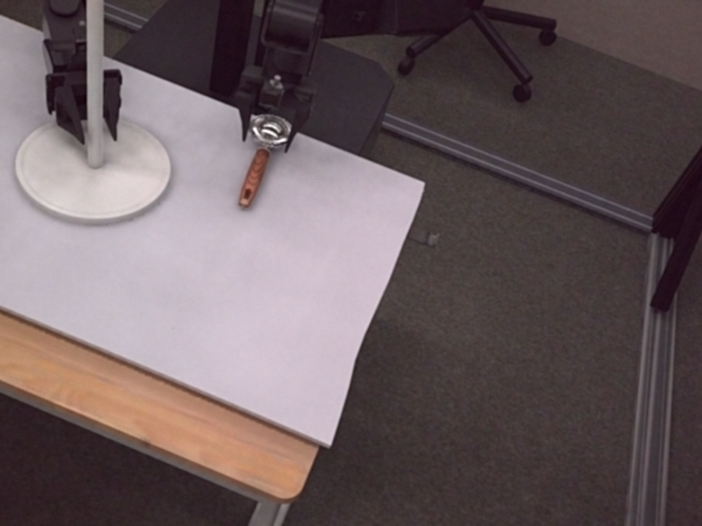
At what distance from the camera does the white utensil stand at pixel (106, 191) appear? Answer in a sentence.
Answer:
The camera sees the white utensil stand at pixel (106, 191) at a depth of 1.17 m.
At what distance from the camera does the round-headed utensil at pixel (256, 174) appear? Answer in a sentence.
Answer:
The camera sees the round-headed utensil at pixel (256, 174) at a depth of 1.24 m.
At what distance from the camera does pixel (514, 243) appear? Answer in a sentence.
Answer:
The camera sees pixel (514, 243) at a depth of 2.18 m.
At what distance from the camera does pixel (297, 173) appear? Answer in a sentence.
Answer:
The camera sees pixel (297, 173) at a depth of 1.29 m.
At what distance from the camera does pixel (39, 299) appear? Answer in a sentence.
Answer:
The camera sees pixel (39, 299) at a depth of 1.04 m.
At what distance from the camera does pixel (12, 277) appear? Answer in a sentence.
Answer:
The camera sees pixel (12, 277) at a depth of 1.05 m.
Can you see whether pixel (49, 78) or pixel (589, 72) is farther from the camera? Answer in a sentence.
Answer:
Of pixel (49, 78) and pixel (589, 72), the more remote from the camera is pixel (589, 72).
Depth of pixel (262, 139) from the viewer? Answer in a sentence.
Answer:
In this image, the depth of pixel (262, 139) is roughly 1.30 m.
